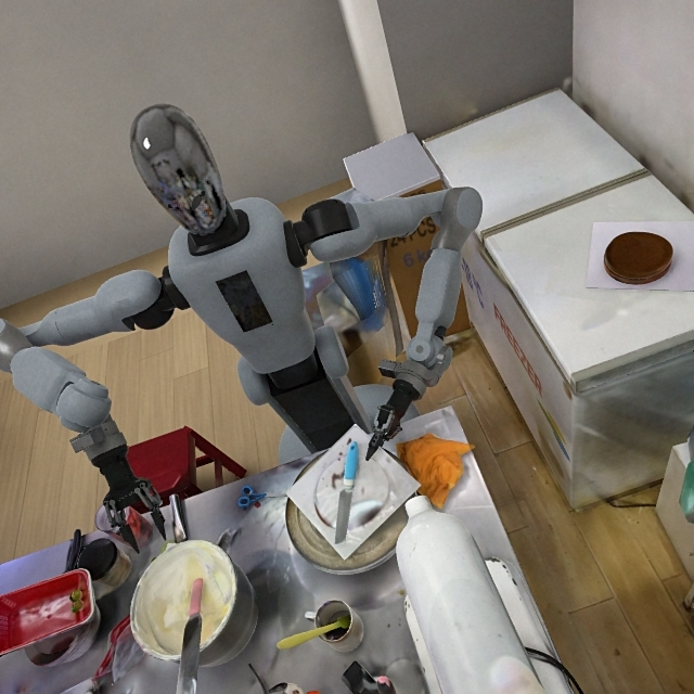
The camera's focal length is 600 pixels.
the white stand mixer seen at (x=493, y=614) ↔ the white mug seen at (x=332, y=606) distance: 0.50 metres
est. distance the white square board seen at (x=377, y=496) to the red plastic container seen at (x=41, y=612): 0.82 metres
the white mug seen at (x=332, y=606) depth value: 1.23 metres
sensor-to-white stand mixer seen at (x=493, y=614) distance: 0.82 metres
the spot at (x=362, y=401)/the white square board seen at (x=377, y=496) closer to camera: the white square board seen at (x=377, y=496)
distance camera to the white freezer lid seen at (x=562, y=312): 1.55 metres
line length the white freezer lid seen at (x=562, y=312) to the spot at (x=422, y=480): 0.58 metres
depth difference (the spot at (x=492, y=97) farther than the red plastic container seen at (x=41, y=612)): 0.83 metres
